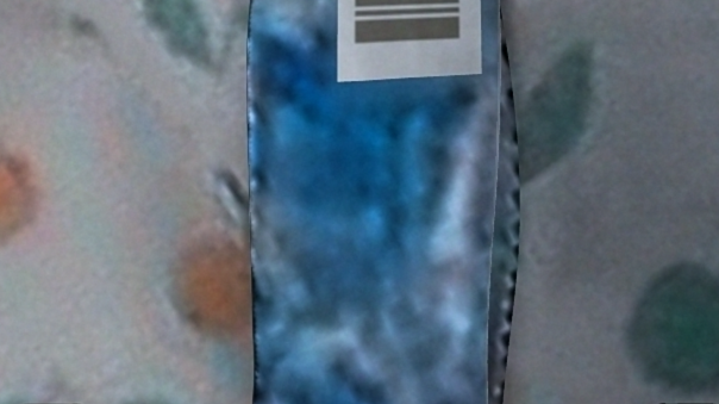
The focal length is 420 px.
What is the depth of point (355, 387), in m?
0.080
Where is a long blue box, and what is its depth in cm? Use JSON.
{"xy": [342, 118], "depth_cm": 8.3}
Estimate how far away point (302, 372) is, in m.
0.081
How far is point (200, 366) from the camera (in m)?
0.102
